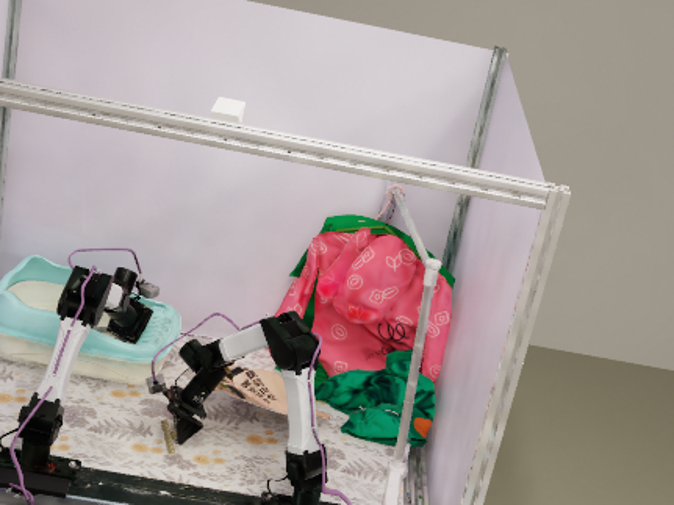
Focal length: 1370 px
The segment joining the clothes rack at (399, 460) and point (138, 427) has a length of 0.64 meters.
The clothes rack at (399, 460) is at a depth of 3.32 meters.
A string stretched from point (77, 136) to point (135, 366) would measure 0.63 meters.
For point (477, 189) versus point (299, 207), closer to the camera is point (477, 189).
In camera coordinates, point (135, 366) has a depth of 3.45 meters.
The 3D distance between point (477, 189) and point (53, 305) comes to 1.65 meters.
